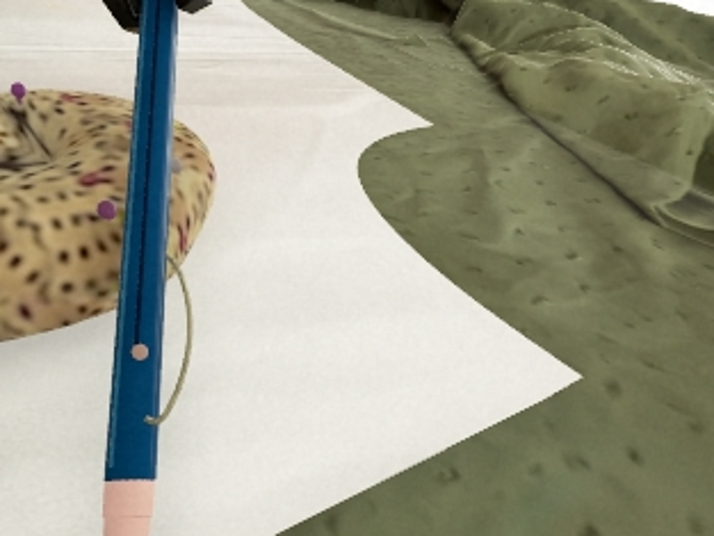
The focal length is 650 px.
the beige dotted pincushion located at (26, 195) to the point at (354, 247) dist = 3 inches
range to the olive green fabric located at (605, 213) = 9 inches
the blue pencil located at (158, 58) to the olive green fabric located at (605, 213) dist = 6 inches
